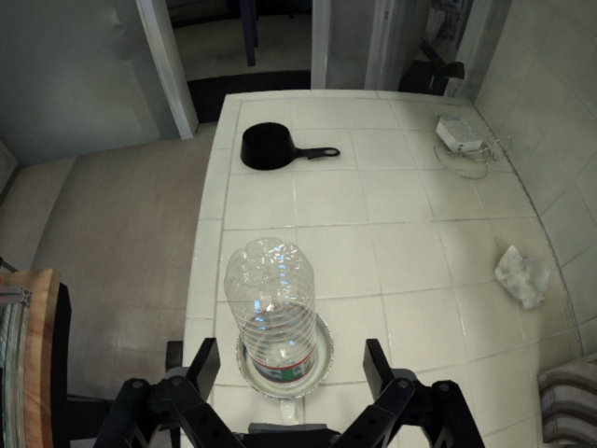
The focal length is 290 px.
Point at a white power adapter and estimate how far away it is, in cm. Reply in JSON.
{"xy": [465, 140], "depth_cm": 48.1}
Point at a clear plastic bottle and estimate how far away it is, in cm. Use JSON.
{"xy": [276, 347], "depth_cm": 19.7}
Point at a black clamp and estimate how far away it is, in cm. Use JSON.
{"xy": [437, 69], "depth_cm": 60.4}
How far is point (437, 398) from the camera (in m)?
0.098
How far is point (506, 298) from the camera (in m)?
0.354
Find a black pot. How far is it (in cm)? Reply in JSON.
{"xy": [274, 138], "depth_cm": 45.9}
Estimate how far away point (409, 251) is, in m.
0.402
